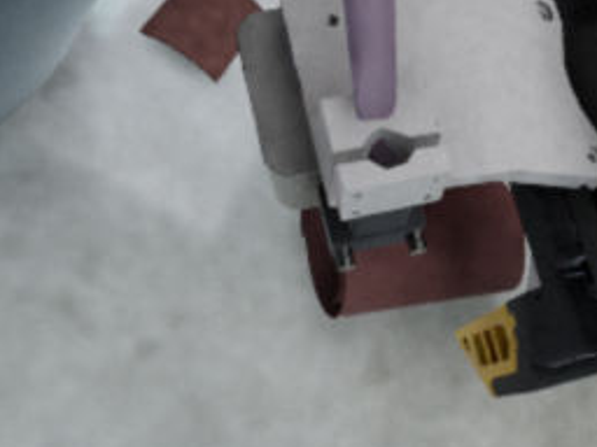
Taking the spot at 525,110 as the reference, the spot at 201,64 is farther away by 12.6 centimeters.
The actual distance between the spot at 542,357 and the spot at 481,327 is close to 4.4 centimeters.
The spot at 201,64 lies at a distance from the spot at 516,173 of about 16.2 centimeters.
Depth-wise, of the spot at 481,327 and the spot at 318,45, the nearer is the spot at 318,45.
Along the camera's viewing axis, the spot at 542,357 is 16.6 centimeters out.
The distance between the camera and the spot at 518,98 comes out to 14.8 centimeters.
